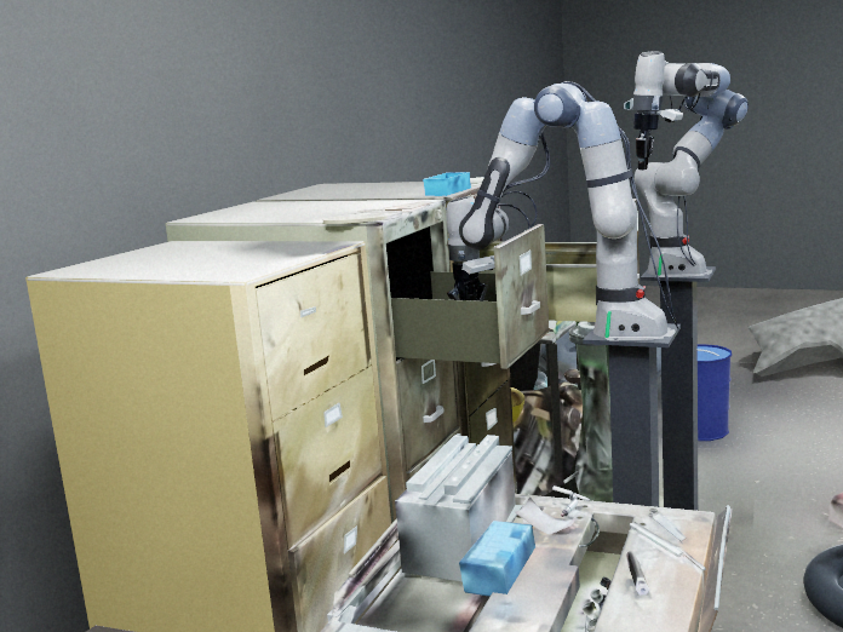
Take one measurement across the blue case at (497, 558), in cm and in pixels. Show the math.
Physical span ≈ 10.2 cm
Endpoints: (473, 543), (520, 572)
Span in the image = sqrt((520 - 473)^2 + (572 - 543)^2) = 55 px
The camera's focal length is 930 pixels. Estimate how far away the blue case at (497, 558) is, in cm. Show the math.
Depth = focal length * physical span / span in the image = 930 * 10.2 / 55 = 172.5 cm
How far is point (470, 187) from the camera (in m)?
3.050
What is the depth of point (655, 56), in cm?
282.9
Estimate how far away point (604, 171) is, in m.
2.431
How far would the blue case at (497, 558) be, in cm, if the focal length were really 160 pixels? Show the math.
Depth = focal length * physical span / span in the image = 160 * 10.2 / 55 = 29.7 cm
